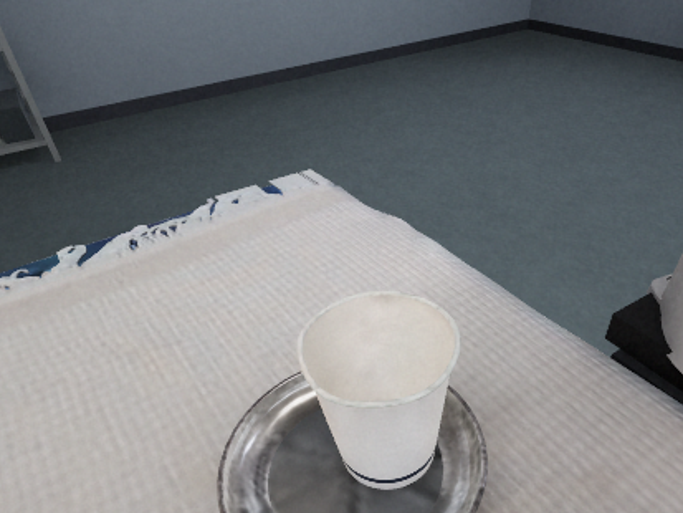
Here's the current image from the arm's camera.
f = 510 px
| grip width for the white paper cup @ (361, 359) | 0.066 metres |
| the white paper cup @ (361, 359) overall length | 0.094 metres |
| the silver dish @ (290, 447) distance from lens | 0.291 metres |
